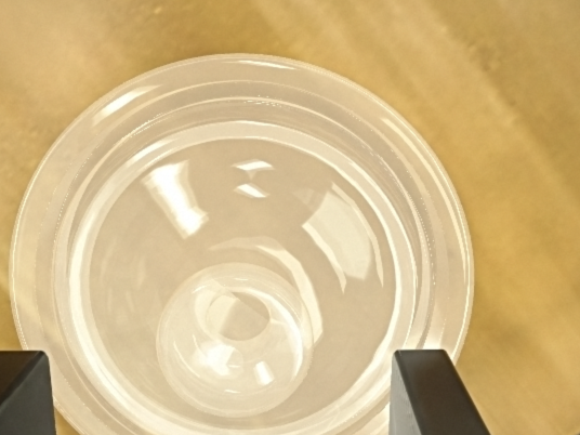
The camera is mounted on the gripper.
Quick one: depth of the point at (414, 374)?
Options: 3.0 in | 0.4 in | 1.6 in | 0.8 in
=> 3.0 in
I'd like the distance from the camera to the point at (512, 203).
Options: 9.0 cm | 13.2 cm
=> 13.2 cm
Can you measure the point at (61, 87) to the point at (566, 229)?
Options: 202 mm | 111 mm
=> 111 mm
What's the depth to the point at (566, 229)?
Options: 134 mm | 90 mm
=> 134 mm
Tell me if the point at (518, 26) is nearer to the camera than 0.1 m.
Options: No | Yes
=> No
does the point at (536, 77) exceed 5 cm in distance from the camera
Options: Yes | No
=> Yes
